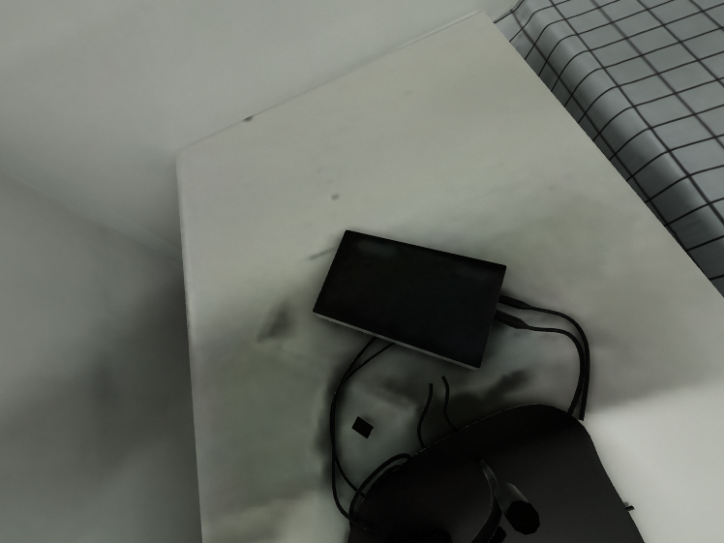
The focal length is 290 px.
Determine the physical width of the black case.
=> 11.5 cm
Please estimate the real-world length of the black case, taking its longest visible dimension.
=> 18.8 cm
